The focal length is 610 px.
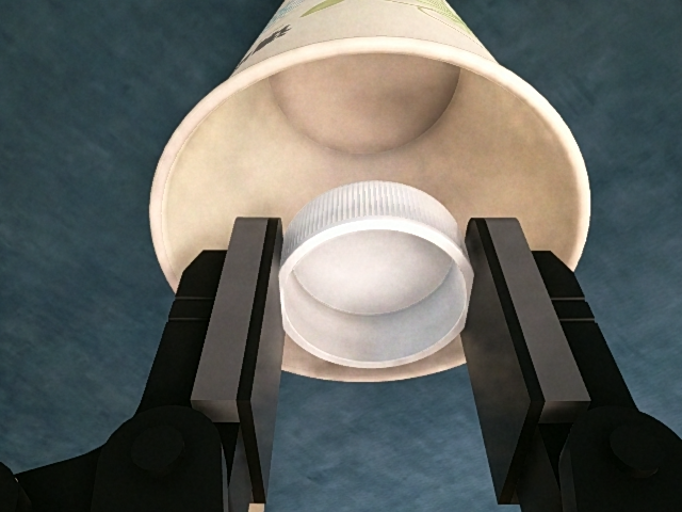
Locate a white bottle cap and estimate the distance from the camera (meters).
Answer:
[395,253], 0.105 meters

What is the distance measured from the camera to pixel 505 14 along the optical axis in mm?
161

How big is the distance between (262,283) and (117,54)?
0.120 meters

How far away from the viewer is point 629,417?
0.063 m

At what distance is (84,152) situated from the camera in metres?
0.191

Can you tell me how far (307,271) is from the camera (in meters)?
0.108

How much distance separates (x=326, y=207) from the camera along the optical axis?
0.093 m

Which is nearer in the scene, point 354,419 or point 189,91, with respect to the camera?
point 189,91

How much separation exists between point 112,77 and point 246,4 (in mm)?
46

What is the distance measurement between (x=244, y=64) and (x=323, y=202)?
0.098 ft

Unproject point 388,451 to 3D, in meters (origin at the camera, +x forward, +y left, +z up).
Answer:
(0.294, -0.023, -0.095)

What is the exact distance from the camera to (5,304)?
9.24 inches

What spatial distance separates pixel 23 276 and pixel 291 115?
0.125 m

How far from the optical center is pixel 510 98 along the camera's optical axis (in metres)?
0.120

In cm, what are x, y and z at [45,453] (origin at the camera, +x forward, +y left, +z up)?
(30.2, 14.7, -9.8)

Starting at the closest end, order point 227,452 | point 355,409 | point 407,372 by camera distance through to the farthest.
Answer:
1. point 227,452
2. point 407,372
3. point 355,409

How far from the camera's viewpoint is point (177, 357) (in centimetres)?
7.6

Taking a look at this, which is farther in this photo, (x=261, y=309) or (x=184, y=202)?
(x=184, y=202)
